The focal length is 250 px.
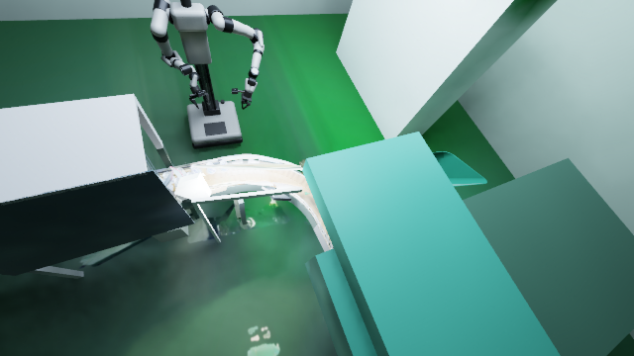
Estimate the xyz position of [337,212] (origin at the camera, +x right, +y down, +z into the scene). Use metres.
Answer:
(0.096, 0.161, 1.167)

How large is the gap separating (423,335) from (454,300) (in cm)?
22.3

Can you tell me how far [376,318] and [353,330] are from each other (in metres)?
0.15

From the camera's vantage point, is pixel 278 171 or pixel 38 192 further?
pixel 278 171

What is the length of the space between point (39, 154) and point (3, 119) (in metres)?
0.23

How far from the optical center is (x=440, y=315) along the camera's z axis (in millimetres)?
1061

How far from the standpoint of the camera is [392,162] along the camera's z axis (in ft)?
4.49

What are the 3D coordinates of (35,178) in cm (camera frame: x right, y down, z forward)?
(-103.5, 0.2, 91.0)

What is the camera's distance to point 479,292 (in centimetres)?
114.7

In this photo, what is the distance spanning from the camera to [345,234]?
1127mm

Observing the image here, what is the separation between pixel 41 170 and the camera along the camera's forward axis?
926 mm

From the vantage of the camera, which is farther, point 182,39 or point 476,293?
point 182,39

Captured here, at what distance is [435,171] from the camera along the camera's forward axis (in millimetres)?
1407

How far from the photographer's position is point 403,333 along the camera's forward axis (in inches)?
39.31

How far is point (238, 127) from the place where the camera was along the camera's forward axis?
256.6cm

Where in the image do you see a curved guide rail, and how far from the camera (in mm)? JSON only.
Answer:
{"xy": [277, 161], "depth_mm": 1787}

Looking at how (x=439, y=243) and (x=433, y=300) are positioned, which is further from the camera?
(x=439, y=243)

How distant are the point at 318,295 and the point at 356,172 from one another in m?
0.69
